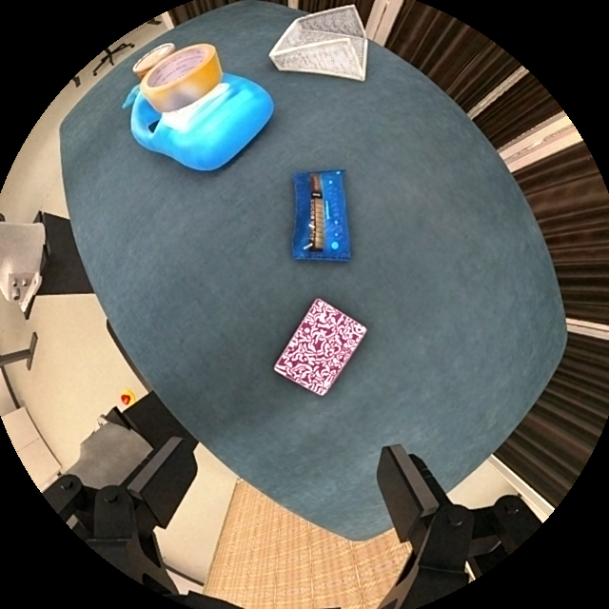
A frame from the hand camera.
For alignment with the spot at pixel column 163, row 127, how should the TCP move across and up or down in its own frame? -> Left 15.1 centimetres and up 26.1 centimetres.
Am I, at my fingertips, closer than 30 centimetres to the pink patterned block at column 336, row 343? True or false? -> True.
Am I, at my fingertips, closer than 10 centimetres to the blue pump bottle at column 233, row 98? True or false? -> False.
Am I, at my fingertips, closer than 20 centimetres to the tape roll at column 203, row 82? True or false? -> False.
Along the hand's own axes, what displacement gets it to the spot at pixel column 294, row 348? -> Left 0.2 centimetres, up 1.1 centimetres and forward 15.5 centimetres.
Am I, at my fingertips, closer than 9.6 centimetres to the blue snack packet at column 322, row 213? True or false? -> False.
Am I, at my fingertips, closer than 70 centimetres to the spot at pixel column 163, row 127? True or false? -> True.
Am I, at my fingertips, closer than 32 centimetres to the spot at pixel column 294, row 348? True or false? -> True.
